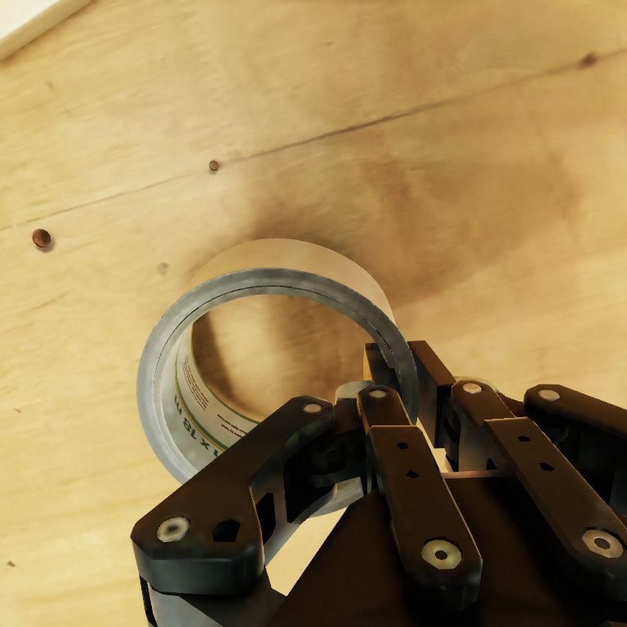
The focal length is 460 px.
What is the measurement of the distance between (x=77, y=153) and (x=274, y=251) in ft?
0.29

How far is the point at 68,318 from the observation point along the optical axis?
0.650 ft

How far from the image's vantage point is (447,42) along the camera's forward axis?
0.542 ft

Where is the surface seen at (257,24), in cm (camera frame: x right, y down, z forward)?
(-2.0, -10.3, 16.3)

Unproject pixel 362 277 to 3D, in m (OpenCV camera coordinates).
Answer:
(0.018, -0.013, 0.167)

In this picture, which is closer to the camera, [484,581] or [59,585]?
[484,581]

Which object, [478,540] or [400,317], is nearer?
[478,540]

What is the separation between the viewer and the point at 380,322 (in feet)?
0.45

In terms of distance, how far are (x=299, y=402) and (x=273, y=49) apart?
0.13 meters

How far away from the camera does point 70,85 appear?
6.64 inches

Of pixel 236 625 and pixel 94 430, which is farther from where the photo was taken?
pixel 94 430

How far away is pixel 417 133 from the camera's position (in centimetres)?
17.5

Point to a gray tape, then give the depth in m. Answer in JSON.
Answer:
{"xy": [179, 424], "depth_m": 0.157}

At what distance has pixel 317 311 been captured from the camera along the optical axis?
7.80 inches

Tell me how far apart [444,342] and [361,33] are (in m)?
0.13

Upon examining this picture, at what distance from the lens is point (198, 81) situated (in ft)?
0.55

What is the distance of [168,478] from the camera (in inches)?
8.87

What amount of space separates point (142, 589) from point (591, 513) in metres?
0.08
